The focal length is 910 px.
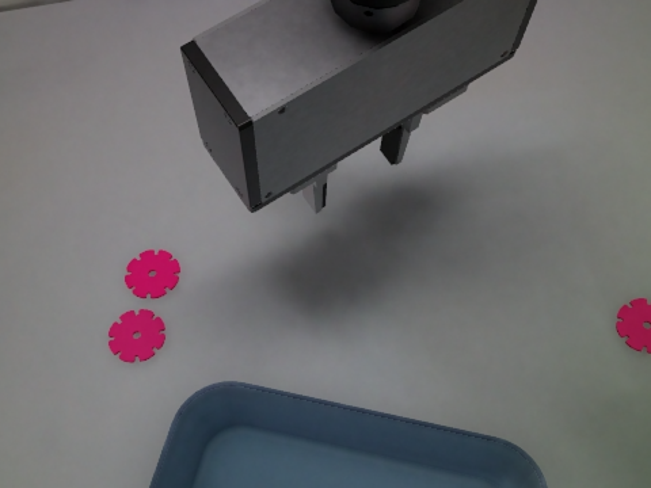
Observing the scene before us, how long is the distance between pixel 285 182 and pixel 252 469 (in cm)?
16.5

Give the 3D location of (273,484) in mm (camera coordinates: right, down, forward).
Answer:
(-27, 125, 475)

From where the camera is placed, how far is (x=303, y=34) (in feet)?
1.16

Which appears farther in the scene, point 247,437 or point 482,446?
point 247,437

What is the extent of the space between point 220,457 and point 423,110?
211 millimetres

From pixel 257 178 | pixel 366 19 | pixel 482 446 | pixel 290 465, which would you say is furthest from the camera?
pixel 290 465

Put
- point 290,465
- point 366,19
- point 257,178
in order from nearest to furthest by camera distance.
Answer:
point 366,19
point 257,178
point 290,465

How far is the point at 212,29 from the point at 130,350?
23.2 centimetres

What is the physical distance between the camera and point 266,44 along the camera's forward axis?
1.150ft

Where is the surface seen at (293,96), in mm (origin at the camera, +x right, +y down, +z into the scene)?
(-12, -55, 343)

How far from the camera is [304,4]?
0.36 metres

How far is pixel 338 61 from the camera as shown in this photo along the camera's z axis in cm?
34.9

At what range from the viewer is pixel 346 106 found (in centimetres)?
37.7

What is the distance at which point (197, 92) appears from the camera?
1.211 ft

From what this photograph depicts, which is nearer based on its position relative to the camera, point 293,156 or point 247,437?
point 293,156

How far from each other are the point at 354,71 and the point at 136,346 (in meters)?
0.24

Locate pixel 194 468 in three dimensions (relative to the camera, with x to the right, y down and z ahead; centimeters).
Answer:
(-6.8, 11.7, 47.7)

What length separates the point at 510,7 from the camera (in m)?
0.39

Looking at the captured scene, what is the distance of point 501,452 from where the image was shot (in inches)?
17.66

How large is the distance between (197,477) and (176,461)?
2.2 centimetres

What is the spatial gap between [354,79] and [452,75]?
7.5 centimetres

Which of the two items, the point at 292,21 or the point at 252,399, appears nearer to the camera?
the point at 292,21

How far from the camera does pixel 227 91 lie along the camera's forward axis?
0.34 m
